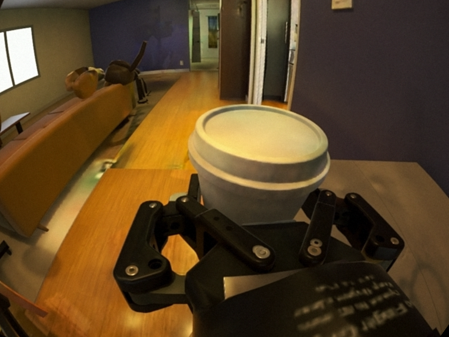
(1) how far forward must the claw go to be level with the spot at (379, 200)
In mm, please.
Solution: ~18 mm
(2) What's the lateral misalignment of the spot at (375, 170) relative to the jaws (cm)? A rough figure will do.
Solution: right by 26 cm
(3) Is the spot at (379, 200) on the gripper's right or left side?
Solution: right
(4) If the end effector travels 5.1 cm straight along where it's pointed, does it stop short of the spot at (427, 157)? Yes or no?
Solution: yes
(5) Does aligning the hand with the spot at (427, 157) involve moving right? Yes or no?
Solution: yes
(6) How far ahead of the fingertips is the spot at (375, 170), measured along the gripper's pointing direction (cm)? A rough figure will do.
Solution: ~8 cm
